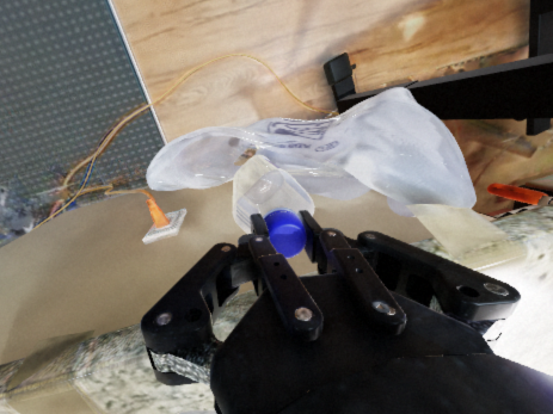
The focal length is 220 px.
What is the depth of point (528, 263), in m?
0.162
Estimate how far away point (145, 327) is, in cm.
7.4
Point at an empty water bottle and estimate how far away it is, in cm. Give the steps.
Pixel: (251, 193)
Endpoints: (233, 200), (297, 181)
Size in pixels = sqrt((297 - 233)^2 + (200 - 181)^2) = 67 px
Real size: about 5.8 cm
Depth = focal length * real size / size in pixels = 220 * 5.8 / 67 = 19.0 cm
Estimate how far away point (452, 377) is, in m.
0.034
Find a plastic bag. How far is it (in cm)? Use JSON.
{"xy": [397, 143], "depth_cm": 24.1}
